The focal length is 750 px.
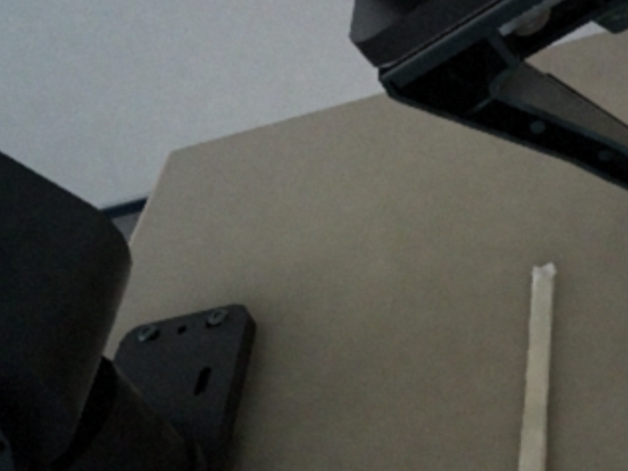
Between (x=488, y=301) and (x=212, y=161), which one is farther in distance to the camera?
(x=212, y=161)

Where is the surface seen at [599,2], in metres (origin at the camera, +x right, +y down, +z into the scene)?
(0.046, -0.038, 0.116)

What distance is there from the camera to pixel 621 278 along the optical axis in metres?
0.307

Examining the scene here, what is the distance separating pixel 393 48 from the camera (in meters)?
0.110

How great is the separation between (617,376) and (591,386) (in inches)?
0.41

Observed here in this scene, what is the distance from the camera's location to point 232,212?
18.22 inches

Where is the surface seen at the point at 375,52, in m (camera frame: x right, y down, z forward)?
(0.009, -0.028, 0.112)

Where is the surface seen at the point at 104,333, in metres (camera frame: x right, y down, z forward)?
(-0.064, 0.030, 0.245)

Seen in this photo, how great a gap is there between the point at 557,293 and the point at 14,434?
0.210 m

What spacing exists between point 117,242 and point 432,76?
0.160m

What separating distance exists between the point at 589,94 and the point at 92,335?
0.302m

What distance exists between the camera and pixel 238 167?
50.0 centimetres

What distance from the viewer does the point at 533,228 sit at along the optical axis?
13.75 inches

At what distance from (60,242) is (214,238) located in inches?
8.36

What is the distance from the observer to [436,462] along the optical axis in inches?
11.09

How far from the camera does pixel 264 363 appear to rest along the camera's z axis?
0.358 meters

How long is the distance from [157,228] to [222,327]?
0.443ft

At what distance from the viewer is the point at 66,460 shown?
0.259 m

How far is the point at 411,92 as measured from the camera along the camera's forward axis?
119 mm
